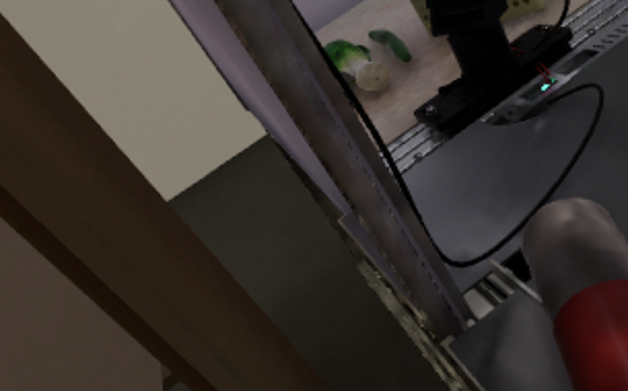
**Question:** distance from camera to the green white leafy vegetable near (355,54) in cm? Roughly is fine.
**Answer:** approx. 90cm

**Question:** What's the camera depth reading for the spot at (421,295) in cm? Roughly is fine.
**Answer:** approx. 37cm

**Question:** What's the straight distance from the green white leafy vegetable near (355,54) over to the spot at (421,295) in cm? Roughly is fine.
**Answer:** approx. 60cm

